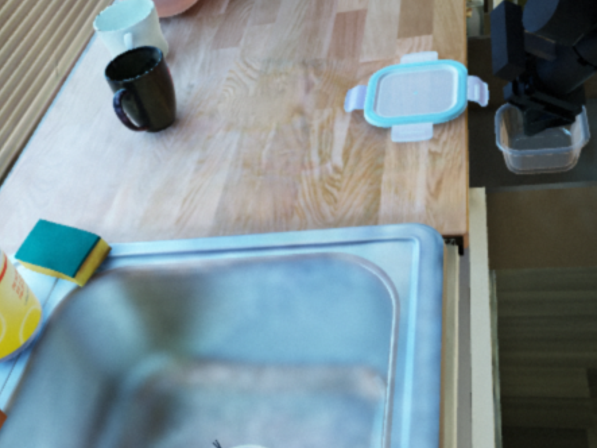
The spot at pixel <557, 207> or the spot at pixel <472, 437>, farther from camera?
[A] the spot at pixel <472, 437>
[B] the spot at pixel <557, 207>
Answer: B
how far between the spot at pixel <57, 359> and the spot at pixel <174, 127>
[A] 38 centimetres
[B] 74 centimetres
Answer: A
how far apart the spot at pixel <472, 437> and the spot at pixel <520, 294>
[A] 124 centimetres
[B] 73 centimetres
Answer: A
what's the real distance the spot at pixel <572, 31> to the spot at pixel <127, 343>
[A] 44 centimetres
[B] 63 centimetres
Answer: B
